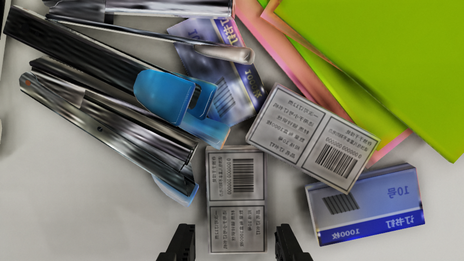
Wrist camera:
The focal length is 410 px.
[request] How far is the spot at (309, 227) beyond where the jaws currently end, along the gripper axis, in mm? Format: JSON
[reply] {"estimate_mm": 20}
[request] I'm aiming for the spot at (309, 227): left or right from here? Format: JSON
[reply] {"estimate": "right"}
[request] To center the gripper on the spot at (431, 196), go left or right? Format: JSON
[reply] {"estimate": "right"}
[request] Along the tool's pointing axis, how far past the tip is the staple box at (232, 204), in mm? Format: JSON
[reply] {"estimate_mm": 9}
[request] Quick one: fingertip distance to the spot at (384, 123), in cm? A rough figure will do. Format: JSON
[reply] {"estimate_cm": 9}
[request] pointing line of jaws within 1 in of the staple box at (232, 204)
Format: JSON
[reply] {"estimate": true}
